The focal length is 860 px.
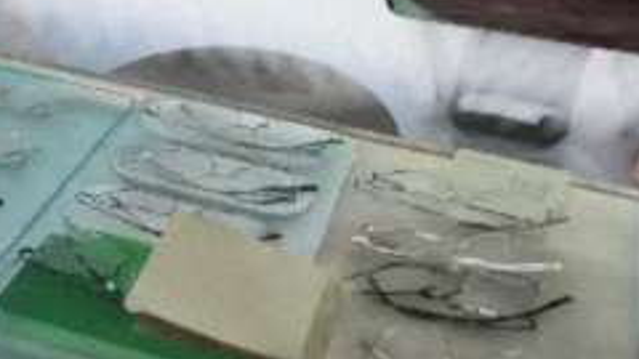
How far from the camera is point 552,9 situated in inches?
16.53

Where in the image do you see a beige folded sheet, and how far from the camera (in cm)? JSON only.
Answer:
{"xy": [272, 323], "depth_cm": 23.7}

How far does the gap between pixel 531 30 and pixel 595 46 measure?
2.8 centimetres

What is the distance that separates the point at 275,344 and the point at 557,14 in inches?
9.78

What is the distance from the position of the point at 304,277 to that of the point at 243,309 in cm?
2.2

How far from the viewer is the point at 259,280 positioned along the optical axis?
250 mm

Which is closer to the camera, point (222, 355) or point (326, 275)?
point (222, 355)

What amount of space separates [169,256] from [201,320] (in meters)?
0.026

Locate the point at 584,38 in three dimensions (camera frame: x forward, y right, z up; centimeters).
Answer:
(40.6, 11.4, 6.1)

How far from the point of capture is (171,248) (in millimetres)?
256

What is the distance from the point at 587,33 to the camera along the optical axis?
15.94 inches

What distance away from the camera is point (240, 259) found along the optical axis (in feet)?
0.839

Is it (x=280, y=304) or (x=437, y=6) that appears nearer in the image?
(x=280, y=304)

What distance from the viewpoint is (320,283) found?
25.3 cm

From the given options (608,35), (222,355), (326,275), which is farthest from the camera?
(608,35)

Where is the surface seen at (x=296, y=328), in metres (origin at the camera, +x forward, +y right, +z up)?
(0.236, -0.006, -0.041)

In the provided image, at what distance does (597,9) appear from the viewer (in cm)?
42.4

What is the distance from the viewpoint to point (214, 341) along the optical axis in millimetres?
238
